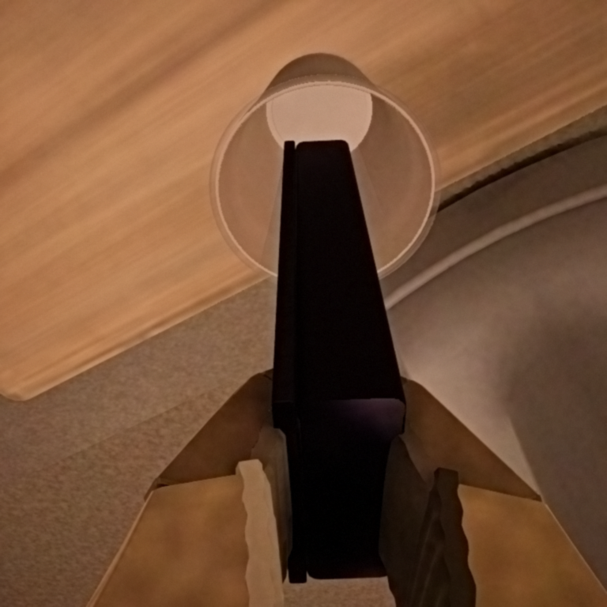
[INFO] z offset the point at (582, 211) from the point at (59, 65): 34.5cm
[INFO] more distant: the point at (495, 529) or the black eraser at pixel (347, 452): The black eraser at pixel (347, 452)
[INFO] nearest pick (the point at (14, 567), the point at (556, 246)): The point at (556, 246)
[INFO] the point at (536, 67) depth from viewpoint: 32.9cm
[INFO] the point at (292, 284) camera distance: 13.2cm
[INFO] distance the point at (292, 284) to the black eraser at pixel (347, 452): 4.1cm
